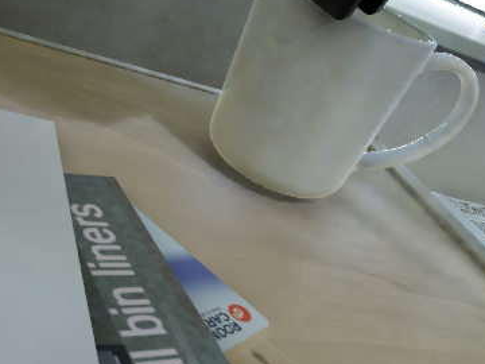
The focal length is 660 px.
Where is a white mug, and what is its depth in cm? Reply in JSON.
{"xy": [313, 99], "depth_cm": 30.8}
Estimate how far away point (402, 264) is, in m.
0.338
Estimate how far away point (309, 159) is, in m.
0.324
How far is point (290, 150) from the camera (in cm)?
32.2
